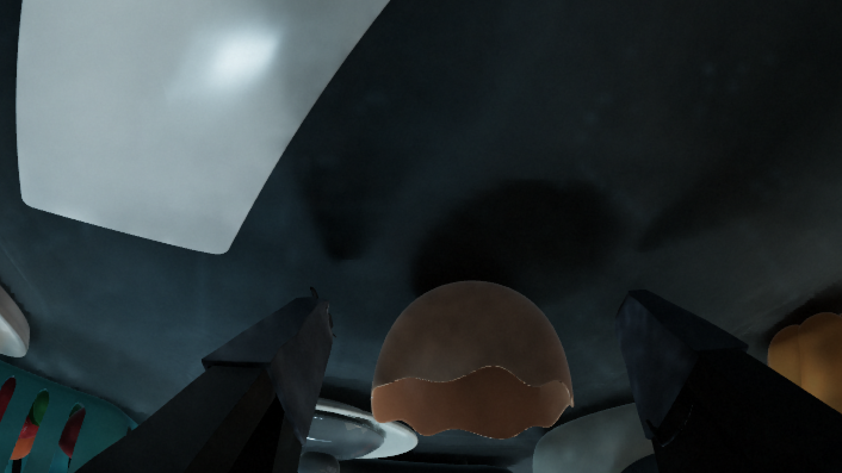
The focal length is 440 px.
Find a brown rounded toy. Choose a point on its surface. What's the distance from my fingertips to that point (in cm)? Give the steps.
Where the fingertips would meet: pixel (474, 319), depth ≈ 9.3 cm
Brown rounded toy: pixel (488, 386), depth ≈ 11.1 cm
Forward = object depth − fingertip depth = 11.1 − 9.3 = 1.8 cm
Right of the fingertips ≈ 0.5 cm
Down from the fingertips ≈ 2.1 cm
Total distance = √(forward² + right² + down²) = √(1.8² + 0.5² + 2.1²) = 2.8 cm
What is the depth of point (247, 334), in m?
0.07
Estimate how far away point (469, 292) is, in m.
0.09
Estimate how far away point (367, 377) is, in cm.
14.9
